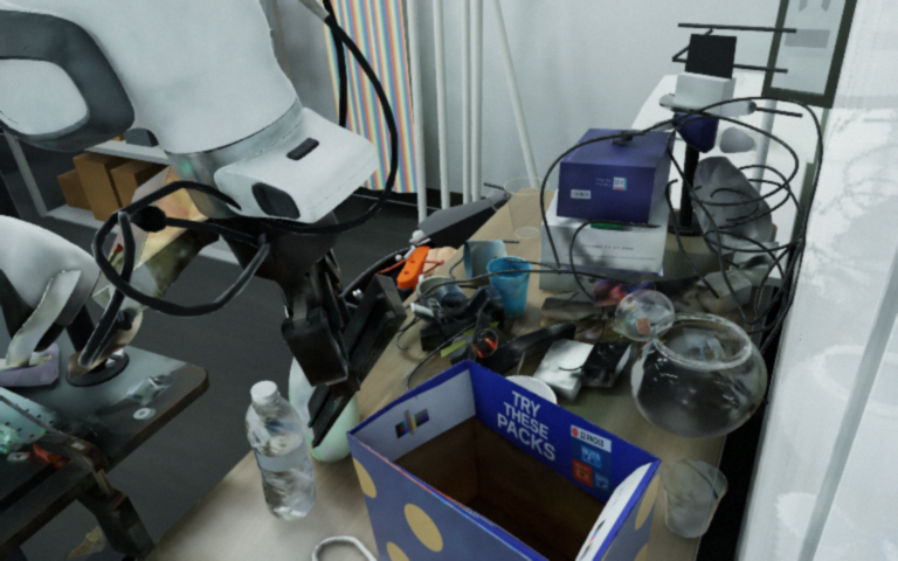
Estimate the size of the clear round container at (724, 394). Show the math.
Physical span ≈ 18.0 cm
Edge pixels: (670, 434), (728, 319)
Apparent span = √((728 - 670)² + (434 - 319)²) = 129 px
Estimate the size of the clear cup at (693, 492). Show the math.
Physical span ≈ 9.0 cm
Edge pixels: (693, 459), (693, 537)
Apparent span = 537 - 459 = 78 px
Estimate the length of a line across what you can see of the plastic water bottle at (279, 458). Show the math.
Physical span ≈ 6.4 cm
Edge pixels: (257, 465), (309, 451)
Apparent span = √((309 - 257)² + (465 - 451)²) = 54 px
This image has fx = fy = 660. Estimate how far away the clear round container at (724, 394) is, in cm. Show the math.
Depth = focal length · physical span / apparent span = 660 · 18.0 / 129 = 92.1 cm
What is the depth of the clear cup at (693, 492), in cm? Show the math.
Depth = focal length · physical span / apparent span = 660 · 9.0 / 78 = 76.2 cm
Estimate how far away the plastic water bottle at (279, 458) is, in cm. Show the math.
Depth = focal length · physical span / apparent span = 660 · 6.4 / 54 = 78.2 cm
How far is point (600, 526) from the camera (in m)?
0.572
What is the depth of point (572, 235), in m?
1.183
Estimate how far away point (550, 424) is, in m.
0.675
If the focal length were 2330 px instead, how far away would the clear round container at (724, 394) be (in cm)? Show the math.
Depth = focal length · physical span / apparent span = 2330 · 18.0 / 129 = 325.1 cm
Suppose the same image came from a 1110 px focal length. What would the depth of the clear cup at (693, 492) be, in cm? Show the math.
Depth = focal length · physical span / apparent span = 1110 · 9.0 / 78 = 128.1 cm
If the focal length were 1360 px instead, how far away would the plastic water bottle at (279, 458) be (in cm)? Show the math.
Depth = focal length · physical span / apparent span = 1360 · 6.4 / 54 = 161.2 cm
